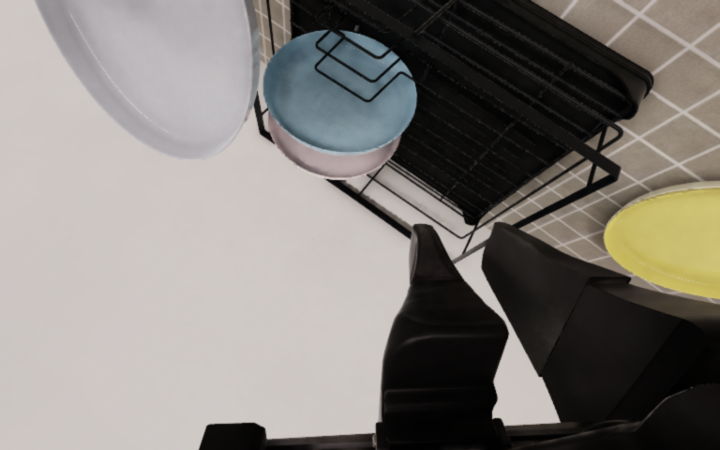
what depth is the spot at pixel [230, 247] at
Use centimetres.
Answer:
The depth is 44.8cm.
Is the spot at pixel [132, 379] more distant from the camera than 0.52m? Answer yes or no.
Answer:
No.
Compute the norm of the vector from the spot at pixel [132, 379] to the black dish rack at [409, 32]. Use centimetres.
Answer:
Close to 49.7cm.
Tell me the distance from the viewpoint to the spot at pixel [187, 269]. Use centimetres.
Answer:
Looks like 42.5cm.
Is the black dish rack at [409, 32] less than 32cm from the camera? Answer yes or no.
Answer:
Yes.
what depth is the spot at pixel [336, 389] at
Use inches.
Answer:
It's roughly 16.4in from the lens.
